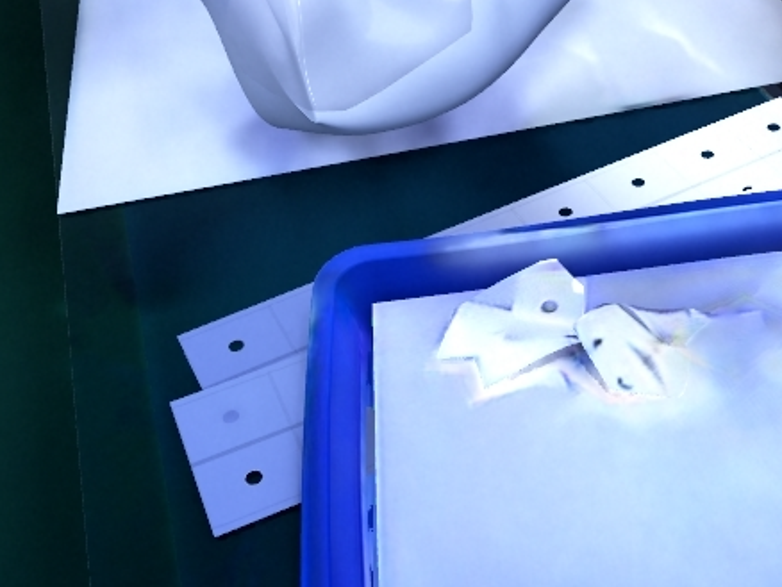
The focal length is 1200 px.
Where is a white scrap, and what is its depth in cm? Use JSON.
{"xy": [529, 334], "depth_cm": 57.6}
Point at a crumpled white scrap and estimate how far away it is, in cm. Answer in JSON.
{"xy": [652, 368], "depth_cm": 55.4}
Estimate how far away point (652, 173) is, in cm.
69.6
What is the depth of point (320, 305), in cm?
58.0
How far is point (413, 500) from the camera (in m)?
0.52
